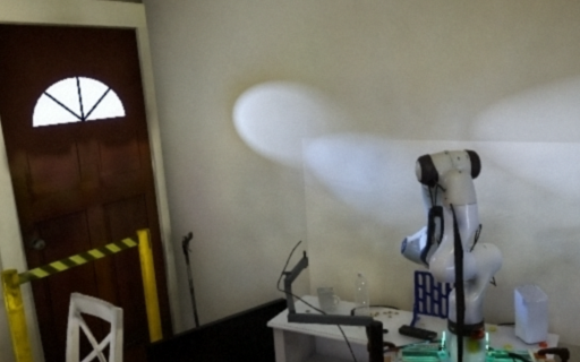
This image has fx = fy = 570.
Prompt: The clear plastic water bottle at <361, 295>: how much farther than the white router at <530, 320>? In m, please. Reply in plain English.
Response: I'd say 0.42 metres.

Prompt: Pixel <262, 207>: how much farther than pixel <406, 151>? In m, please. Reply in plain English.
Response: I'd say 0.53 metres.

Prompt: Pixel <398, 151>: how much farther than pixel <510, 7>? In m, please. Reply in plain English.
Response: I'd say 0.38 metres.

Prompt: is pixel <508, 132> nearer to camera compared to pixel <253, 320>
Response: Yes

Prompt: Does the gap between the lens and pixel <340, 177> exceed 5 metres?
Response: No

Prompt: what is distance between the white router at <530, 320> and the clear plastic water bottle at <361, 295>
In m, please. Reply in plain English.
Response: 0.75 metres

